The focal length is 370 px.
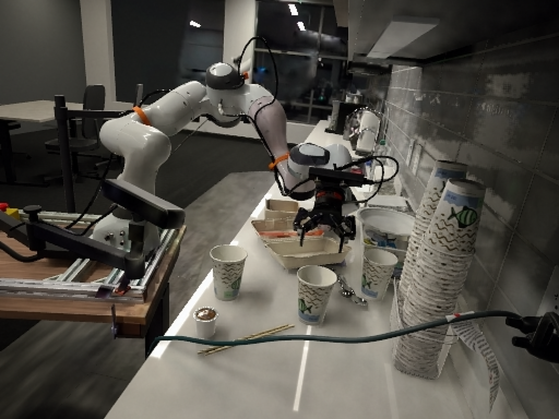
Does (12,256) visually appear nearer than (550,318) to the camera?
No

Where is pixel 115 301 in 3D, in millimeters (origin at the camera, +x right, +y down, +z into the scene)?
(-441, 248, 984)

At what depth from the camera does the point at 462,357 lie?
0.711m

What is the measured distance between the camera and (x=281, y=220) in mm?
1280

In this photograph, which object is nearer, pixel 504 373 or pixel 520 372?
pixel 520 372

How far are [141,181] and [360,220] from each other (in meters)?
0.668

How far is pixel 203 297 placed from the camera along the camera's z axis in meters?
0.886

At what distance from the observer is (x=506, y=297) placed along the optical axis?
0.618m

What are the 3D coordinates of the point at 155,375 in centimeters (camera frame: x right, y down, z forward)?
(-22.0, 29.5, 65.0)

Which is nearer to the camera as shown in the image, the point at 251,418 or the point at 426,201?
the point at 251,418

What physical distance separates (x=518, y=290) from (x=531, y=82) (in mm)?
363

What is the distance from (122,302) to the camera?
0.987 metres

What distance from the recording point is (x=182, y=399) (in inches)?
23.96

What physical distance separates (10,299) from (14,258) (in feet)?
0.723

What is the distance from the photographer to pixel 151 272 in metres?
1.081

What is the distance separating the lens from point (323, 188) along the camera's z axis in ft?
3.063

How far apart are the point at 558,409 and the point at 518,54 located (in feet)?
2.030
